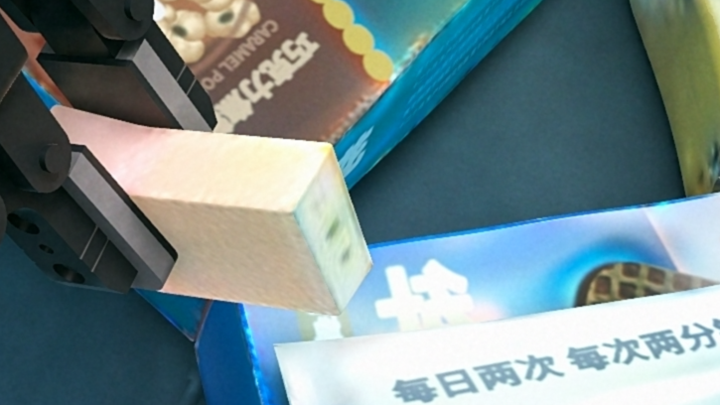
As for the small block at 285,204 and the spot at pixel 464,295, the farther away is the spot at pixel 464,295.
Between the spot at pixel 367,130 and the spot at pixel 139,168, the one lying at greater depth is the spot at pixel 367,130.
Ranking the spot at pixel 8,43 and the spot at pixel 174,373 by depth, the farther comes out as the spot at pixel 174,373.
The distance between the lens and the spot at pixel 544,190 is 0.710 metres.
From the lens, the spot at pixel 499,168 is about 0.711 metres away.
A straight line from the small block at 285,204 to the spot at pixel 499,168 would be 0.255 metres long.
